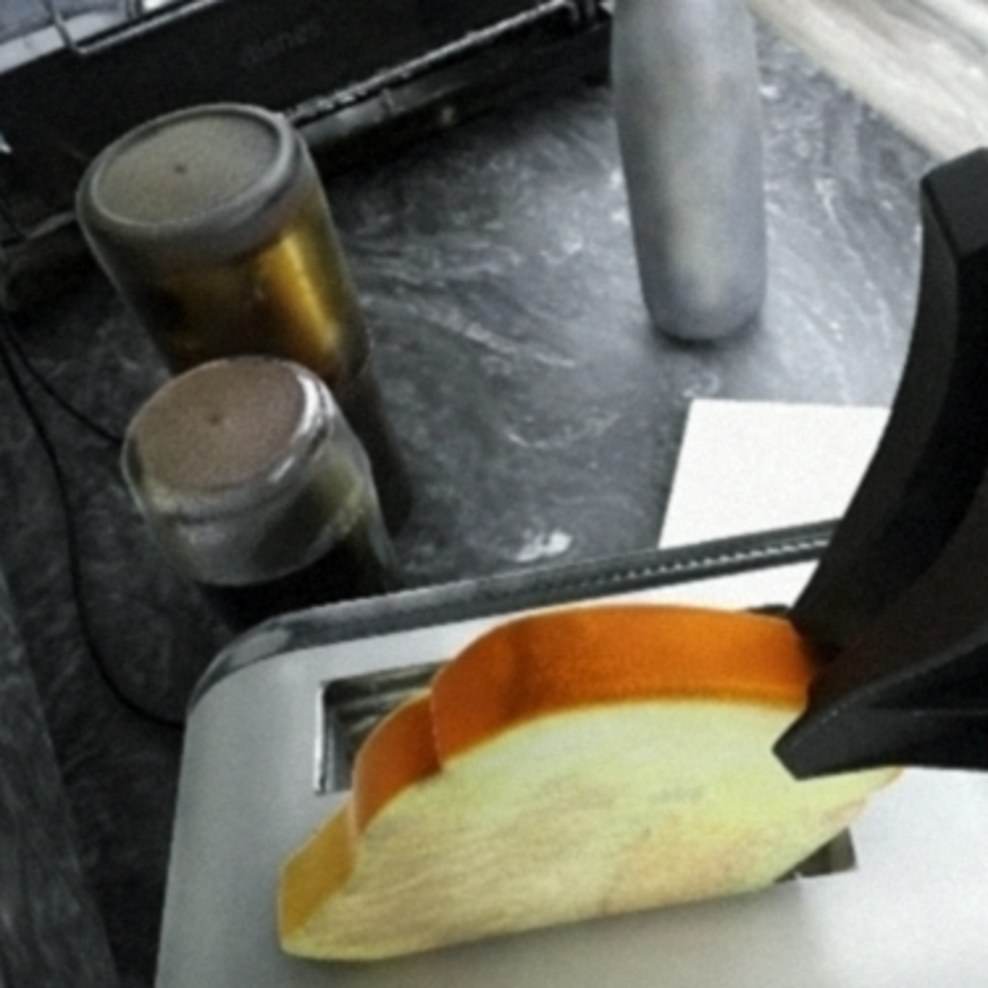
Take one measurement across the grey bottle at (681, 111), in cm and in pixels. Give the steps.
Actual size ≈ 7.0 cm
Opposite edges: (615, 119), (761, 103)
Size in pixels = sqrt((761 - 615)^2 + (119 - 103)^2) = 147 px
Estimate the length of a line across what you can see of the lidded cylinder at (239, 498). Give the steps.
Actual size ≈ 8.1 cm
Opposite edges: (148, 528), (367, 458)
Size in pixels = sqrt((367 - 148)^2 + (528 - 458)^2) = 230 px
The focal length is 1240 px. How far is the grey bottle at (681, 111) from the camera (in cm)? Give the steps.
Distance = focal length * actual size / size in pixels = 1240 * 7.0 / 147 = 59.0 cm
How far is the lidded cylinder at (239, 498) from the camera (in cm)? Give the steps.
Distance = focal length * actual size / size in pixels = 1240 * 8.1 / 230 = 43.7 cm
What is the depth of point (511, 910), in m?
0.285
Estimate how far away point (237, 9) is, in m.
0.702
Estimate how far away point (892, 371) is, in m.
0.657
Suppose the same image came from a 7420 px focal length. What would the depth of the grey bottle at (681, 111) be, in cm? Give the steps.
Distance = focal length * actual size / size in pixels = 7420 * 7.0 / 147 = 353.3 cm
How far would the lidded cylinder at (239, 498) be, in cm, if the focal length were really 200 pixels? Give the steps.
Distance = focal length * actual size / size in pixels = 200 * 8.1 / 230 = 7.0 cm
